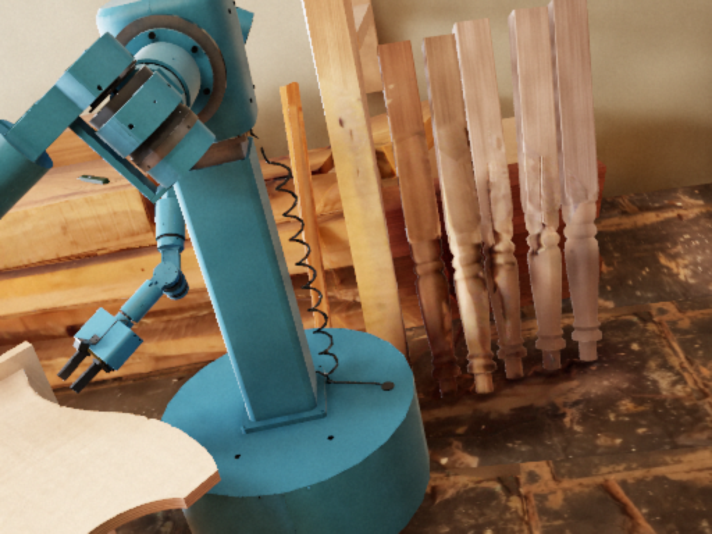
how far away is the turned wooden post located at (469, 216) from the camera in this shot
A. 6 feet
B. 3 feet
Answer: A
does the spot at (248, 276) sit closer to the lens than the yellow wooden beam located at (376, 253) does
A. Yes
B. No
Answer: A
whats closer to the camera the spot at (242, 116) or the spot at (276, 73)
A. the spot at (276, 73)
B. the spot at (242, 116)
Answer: B
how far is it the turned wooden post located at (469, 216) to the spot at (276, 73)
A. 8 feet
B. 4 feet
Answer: B
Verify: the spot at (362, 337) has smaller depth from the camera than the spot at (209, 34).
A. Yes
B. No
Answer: B
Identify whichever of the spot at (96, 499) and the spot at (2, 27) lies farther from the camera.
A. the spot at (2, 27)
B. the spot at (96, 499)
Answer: A
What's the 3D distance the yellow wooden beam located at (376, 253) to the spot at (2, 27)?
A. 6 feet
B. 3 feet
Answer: A
